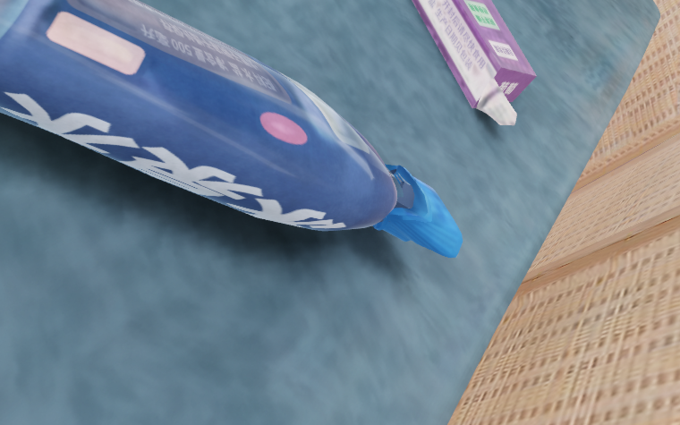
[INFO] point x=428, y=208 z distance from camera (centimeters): 28.7
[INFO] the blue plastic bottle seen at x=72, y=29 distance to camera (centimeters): 19.3
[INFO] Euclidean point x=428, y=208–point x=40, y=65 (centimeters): 18.0
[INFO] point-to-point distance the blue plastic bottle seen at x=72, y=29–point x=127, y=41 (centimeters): 1.9
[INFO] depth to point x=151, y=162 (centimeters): 21.3
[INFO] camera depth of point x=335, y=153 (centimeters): 24.6
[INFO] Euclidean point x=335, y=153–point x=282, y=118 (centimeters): 2.7
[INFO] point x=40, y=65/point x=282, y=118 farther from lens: point x=282, y=118
